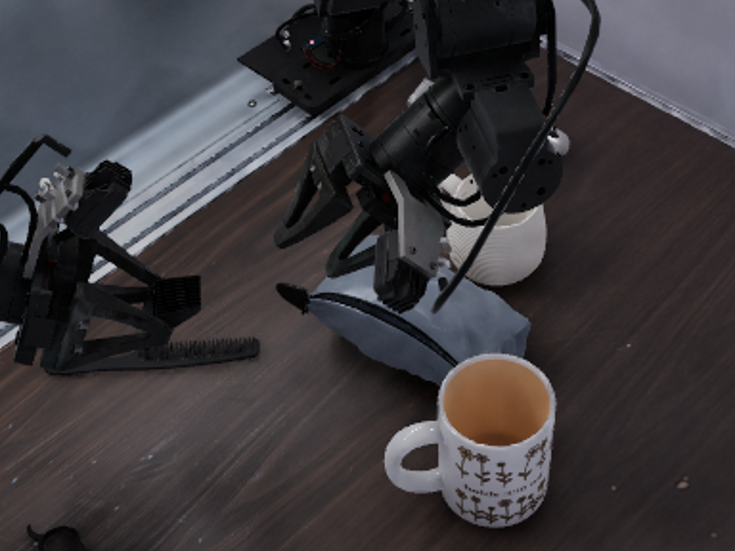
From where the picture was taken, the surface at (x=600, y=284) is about 111 cm away.
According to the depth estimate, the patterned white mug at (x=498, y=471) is 89 cm from the camera.
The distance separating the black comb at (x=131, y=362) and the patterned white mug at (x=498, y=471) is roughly 36 cm.
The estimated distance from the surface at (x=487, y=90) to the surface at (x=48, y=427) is 49 cm.
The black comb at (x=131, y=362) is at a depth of 107 cm.
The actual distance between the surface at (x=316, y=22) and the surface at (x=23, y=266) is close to 61 cm.
